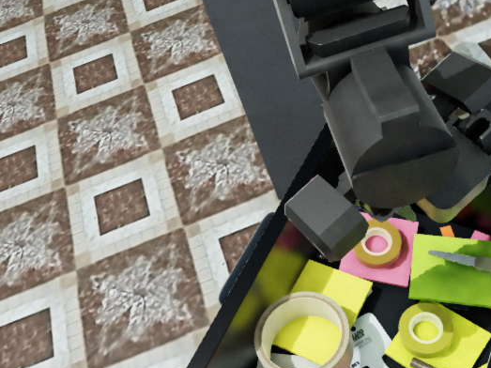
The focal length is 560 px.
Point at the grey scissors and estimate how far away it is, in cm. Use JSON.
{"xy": [489, 266], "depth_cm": 56.9}
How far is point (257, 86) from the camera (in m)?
0.70
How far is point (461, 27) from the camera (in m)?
1.09
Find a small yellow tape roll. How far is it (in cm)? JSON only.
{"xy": [442, 321], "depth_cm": 54.6}
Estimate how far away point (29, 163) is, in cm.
109.4
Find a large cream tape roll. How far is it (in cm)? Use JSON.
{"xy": [341, 361], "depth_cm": 50.5}
